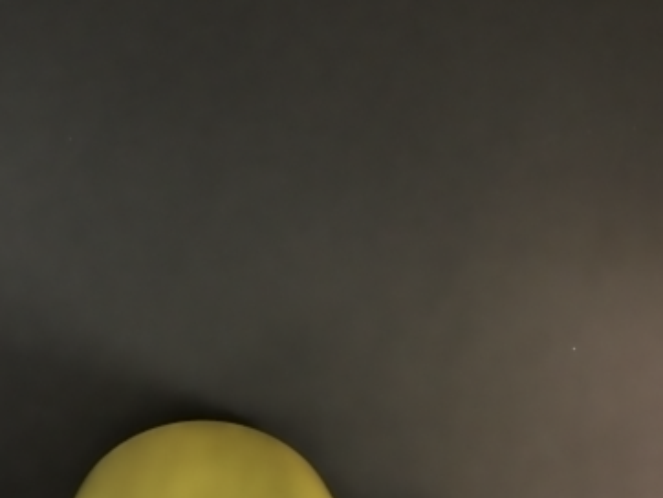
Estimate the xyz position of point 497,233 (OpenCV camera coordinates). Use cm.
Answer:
(5.4, -0.5, 20.5)

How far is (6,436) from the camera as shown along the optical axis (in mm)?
177

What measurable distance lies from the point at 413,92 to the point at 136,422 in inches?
5.28

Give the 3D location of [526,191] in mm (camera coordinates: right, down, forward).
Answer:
(65, -19, 207)

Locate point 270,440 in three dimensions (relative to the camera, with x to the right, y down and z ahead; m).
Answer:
(-0.017, 0.055, 0.179)

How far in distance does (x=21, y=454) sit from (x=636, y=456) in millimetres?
223

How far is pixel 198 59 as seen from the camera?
0.603ft

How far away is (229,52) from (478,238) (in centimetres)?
9.7

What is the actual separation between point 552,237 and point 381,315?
6.5 centimetres

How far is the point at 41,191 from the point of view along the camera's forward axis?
0.176 m

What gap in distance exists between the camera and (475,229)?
20.4 centimetres

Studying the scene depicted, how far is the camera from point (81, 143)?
17.8cm

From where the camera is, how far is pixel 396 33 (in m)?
0.196

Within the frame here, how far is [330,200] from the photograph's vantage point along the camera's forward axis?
0.194 metres

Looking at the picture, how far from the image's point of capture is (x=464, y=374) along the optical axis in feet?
0.675

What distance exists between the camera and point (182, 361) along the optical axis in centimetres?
18.7
